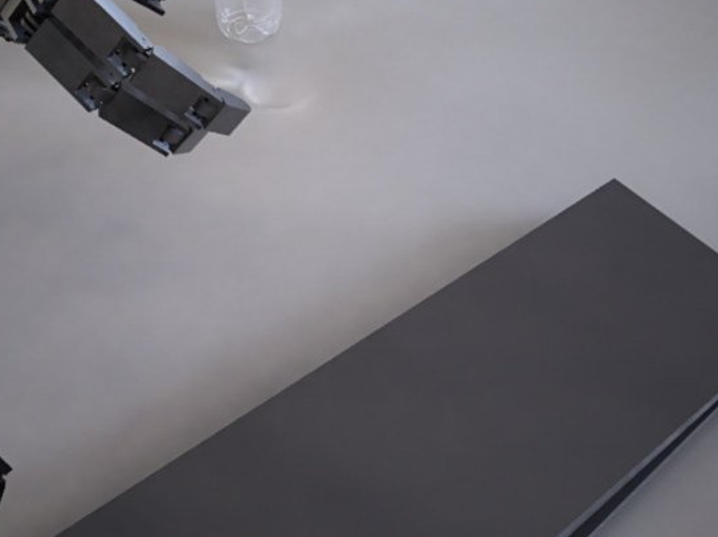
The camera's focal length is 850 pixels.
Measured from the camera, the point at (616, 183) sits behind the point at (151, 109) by 4.8 inches.
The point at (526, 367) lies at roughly 21.0 inches from the camera.
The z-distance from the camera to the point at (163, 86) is 20.2 inches.
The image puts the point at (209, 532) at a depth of 17.8 inches.
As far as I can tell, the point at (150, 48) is 19.9 inches from the camera.
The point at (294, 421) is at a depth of 19.6 inches.
